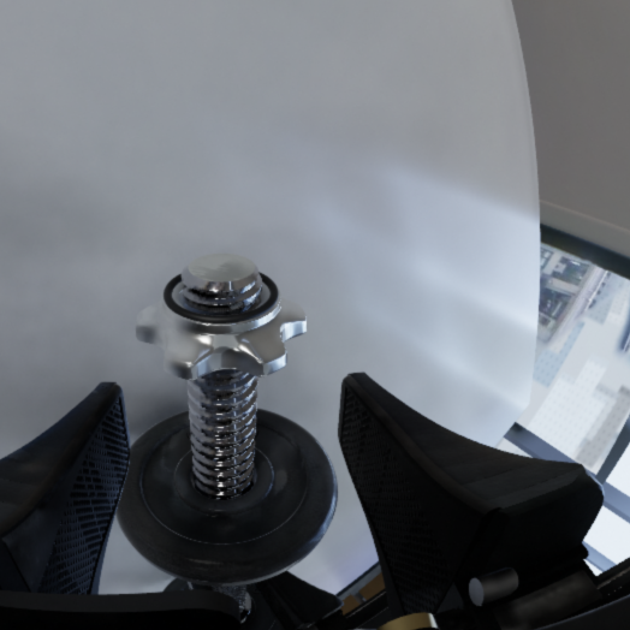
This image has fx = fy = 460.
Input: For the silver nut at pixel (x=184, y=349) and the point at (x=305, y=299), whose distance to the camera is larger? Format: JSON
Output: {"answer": "point at (x=305, y=299)"}
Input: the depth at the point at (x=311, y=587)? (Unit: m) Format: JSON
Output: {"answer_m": 0.213}
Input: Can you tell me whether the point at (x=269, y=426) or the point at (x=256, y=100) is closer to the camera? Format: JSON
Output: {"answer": "point at (x=256, y=100)"}
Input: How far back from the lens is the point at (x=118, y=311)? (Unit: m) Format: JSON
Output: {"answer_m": 0.169}
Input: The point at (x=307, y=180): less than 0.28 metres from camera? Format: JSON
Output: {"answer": true}
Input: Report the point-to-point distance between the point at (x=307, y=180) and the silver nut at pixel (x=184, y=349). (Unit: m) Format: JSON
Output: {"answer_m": 0.105}
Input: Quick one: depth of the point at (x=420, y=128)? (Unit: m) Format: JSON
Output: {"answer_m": 0.225}
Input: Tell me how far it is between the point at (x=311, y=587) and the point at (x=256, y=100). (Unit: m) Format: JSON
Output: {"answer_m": 0.234}
